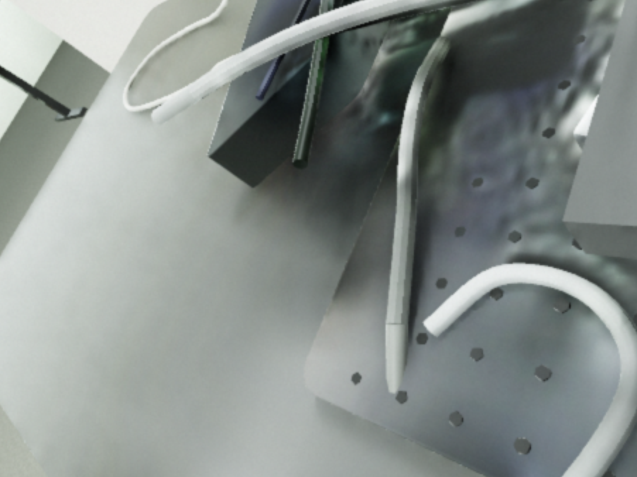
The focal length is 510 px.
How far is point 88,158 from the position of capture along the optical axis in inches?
27.94

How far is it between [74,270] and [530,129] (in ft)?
1.604

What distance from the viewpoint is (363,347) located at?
23.3cm

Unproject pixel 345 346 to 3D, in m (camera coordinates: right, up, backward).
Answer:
(0.013, -0.051, -0.240)

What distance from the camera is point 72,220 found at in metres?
0.629

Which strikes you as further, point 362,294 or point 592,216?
point 362,294

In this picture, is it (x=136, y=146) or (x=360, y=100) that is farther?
(x=136, y=146)

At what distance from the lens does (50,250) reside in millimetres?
632

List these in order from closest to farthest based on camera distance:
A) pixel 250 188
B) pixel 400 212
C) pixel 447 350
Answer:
1. pixel 447 350
2. pixel 400 212
3. pixel 250 188

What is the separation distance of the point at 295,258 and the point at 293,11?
7.47 inches

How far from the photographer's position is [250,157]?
366 mm

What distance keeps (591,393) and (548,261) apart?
0.050 m

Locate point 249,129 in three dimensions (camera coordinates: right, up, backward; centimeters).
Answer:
(-4.8, 7.6, -35.0)

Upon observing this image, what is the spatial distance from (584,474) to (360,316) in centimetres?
11.3

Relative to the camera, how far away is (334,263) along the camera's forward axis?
293 mm

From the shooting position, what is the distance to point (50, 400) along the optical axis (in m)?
0.445

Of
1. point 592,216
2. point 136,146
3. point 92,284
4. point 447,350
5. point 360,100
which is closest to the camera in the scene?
point 592,216

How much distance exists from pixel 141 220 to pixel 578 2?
0.401m

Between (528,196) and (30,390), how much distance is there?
47.6 centimetres

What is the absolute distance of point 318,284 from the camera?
0.294m

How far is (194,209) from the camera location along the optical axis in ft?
1.428

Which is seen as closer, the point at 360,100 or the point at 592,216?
the point at 592,216

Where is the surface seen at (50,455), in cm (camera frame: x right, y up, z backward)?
(-21.0, -17.0, -40.2)
